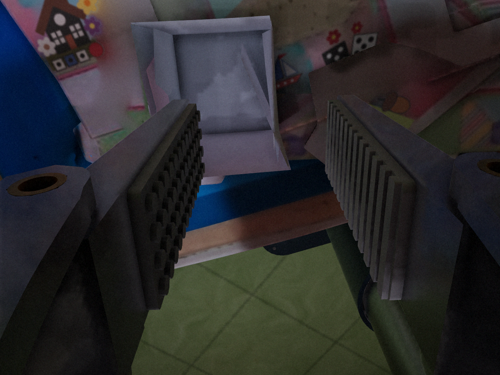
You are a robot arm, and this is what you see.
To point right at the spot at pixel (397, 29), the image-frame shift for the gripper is up.
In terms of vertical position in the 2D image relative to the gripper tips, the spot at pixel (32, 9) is further up.
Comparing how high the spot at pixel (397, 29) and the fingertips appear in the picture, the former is higher.
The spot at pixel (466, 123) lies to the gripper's right.
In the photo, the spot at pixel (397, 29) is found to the right of the gripper.
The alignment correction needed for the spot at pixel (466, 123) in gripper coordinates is 107 millimeters right and 21 millimeters down.
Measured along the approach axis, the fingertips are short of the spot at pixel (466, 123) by 81 millimeters.
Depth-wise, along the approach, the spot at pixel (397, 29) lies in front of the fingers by 84 millimeters.
